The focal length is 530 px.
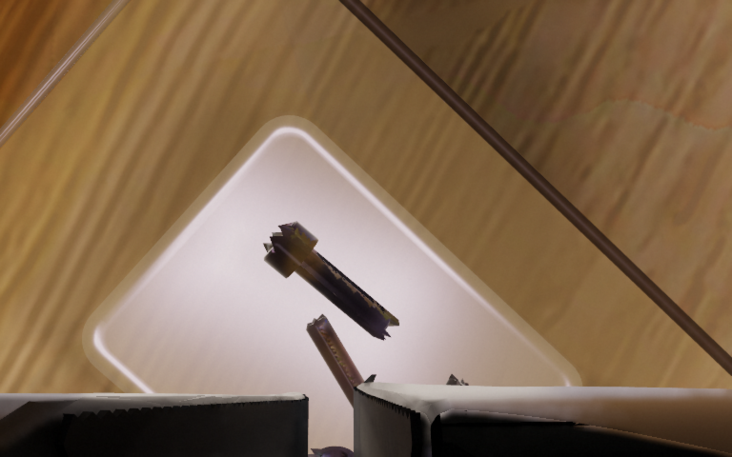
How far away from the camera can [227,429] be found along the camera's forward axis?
37mm

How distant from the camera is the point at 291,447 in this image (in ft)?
0.204

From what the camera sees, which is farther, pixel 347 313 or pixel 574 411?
pixel 347 313

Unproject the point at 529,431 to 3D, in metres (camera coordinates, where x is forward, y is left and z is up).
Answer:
(0.026, -0.008, -0.010)

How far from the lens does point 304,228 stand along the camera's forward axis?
0.387 feet

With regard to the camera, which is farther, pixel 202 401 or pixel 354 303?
pixel 354 303

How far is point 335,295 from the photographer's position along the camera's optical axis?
0.118 m

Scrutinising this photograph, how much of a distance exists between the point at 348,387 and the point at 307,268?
0.096 ft

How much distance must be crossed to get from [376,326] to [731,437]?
4.21 inches

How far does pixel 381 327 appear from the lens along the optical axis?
0.395ft

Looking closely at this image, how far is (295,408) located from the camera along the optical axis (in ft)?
0.213

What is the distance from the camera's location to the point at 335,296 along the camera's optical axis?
0.118 meters

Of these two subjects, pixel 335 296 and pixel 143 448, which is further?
pixel 335 296

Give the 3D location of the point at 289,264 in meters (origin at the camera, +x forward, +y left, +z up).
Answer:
(0.114, 0.017, -0.008)

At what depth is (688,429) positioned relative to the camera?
1.5cm

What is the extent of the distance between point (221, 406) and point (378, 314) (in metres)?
0.086
